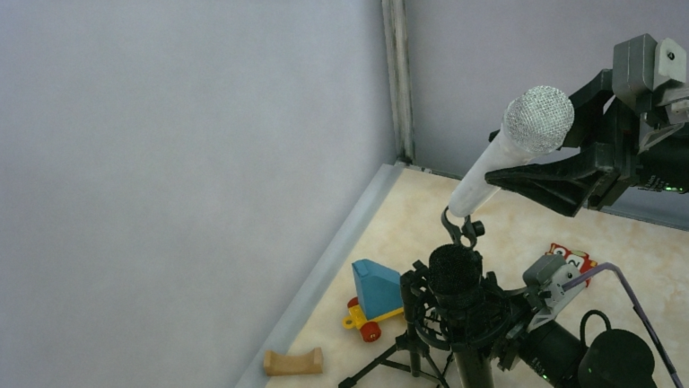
Question: Which of the spot at pixel (401, 206) and the black microphone tripod at (411, 300) is at the front, depth-wise?
Answer: The black microphone tripod at (411, 300).

Question: Which of the spot at pixel (384, 124) and the light wooden block at (274, 360) is at the front, depth-wise?
Answer: The light wooden block at (274, 360).

Question: Which of the spot at pixel (684, 321) and the white microphone at (544, 113) is at the front, depth-wise?
Answer: The white microphone at (544, 113).

Question: Which of the spot at pixel (543, 119) and the spot at pixel (598, 260) is at the front, depth-wise?
Answer: The spot at pixel (543, 119).

